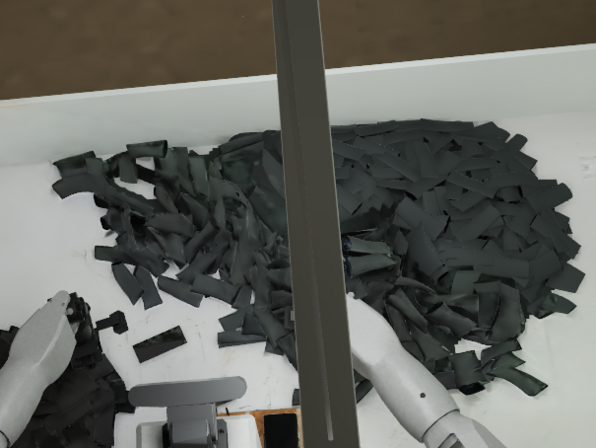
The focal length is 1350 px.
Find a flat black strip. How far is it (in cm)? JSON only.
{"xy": [169, 337], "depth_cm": 303.2}
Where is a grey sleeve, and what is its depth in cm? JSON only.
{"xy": [126, 286], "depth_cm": 310.7}
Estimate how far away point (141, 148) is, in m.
3.243
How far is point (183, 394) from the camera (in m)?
2.001
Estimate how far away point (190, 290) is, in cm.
306.5
